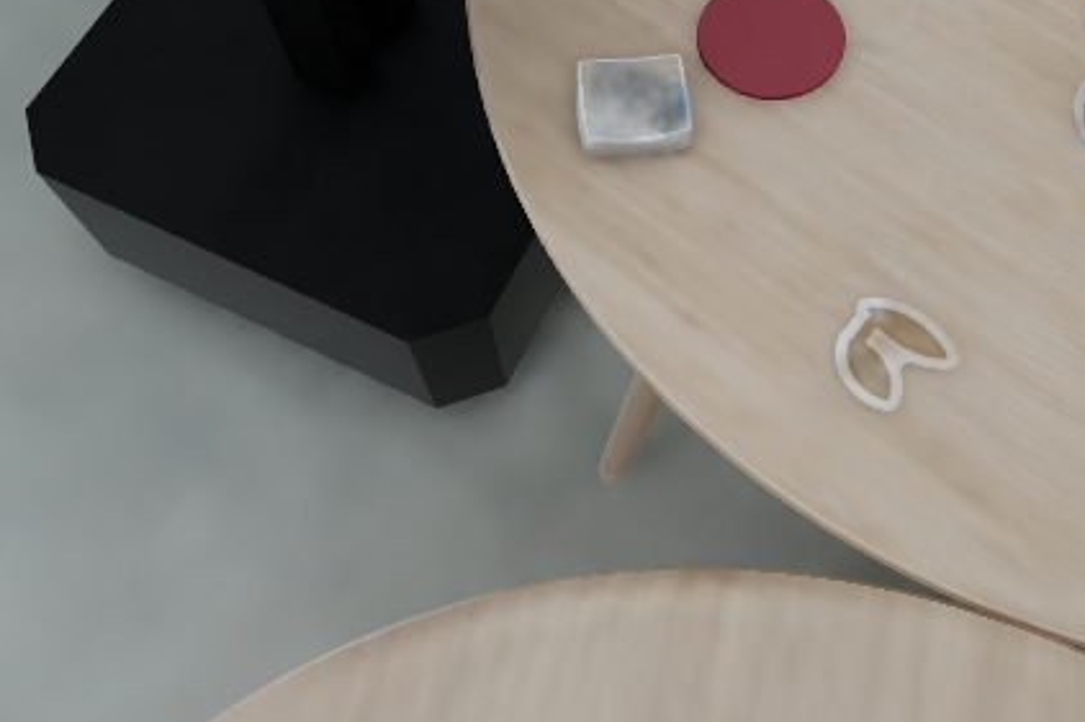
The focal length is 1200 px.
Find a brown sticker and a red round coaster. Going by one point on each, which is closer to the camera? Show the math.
Brown sticker: at (906, 340), depth ≈ 64.2 cm
Red round coaster: at (736, 44), depth ≈ 72.4 cm
Comparison: 64.2 < 72.4
Closer to the camera: brown sticker
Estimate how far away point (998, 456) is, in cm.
61.6
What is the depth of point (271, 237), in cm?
128.9
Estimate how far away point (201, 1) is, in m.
1.428
